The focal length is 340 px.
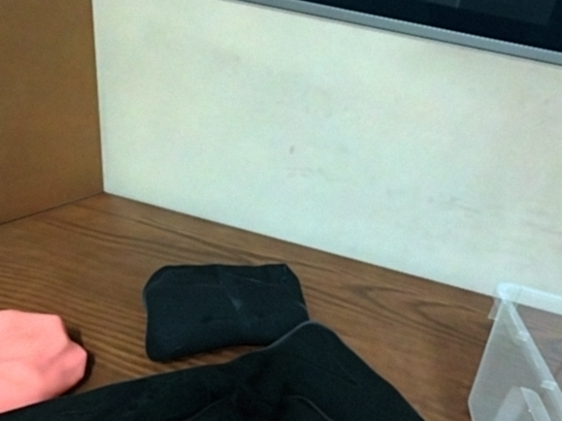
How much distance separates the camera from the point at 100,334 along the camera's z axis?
1.261 feet

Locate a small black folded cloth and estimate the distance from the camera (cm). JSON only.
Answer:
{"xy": [171, 301], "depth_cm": 36.8}

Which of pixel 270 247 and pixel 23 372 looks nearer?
pixel 23 372

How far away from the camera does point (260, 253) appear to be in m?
0.582

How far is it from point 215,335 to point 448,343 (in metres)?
0.297

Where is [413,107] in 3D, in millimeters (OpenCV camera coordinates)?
(209, -155, 499)

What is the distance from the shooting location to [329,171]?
1.881 ft

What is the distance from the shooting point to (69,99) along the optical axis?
2.059 ft

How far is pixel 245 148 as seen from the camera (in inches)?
24.14

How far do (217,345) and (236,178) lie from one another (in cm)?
34.1

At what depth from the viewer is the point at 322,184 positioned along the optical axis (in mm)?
585

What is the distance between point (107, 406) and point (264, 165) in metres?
0.432

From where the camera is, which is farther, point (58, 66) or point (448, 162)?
point (58, 66)

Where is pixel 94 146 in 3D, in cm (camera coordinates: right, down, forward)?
(-31.8, -11.0, 69.4)

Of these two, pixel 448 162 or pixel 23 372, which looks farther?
pixel 448 162

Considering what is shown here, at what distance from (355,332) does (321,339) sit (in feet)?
0.390

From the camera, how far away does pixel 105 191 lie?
73.8cm

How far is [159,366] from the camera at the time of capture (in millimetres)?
350
